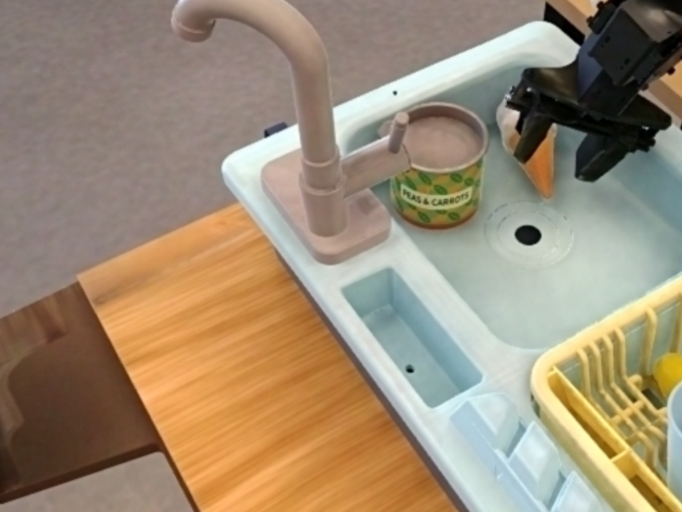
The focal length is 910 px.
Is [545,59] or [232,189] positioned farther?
[545,59]

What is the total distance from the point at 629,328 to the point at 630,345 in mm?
18

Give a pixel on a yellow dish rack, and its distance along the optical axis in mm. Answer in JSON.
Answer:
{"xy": [628, 484], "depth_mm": 426}

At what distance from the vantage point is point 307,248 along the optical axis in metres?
0.540

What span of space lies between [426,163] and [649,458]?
0.768 ft

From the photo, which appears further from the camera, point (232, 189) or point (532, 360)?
point (232, 189)

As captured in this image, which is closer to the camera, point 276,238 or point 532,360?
point 532,360

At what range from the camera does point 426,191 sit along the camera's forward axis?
588mm

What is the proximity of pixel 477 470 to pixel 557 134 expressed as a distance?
310 mm

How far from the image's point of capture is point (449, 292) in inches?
20.33

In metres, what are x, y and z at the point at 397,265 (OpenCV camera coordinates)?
(0.033, 0.006, 0.530)

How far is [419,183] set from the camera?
585 millimetres

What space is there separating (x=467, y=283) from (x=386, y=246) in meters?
0.077

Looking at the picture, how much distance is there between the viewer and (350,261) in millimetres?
534

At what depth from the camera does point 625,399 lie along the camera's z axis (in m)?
0.498

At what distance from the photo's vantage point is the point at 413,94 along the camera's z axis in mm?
623

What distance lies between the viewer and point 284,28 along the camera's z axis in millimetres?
431

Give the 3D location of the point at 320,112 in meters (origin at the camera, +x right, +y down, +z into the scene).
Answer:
(-0.010, -0.073, 0.462)
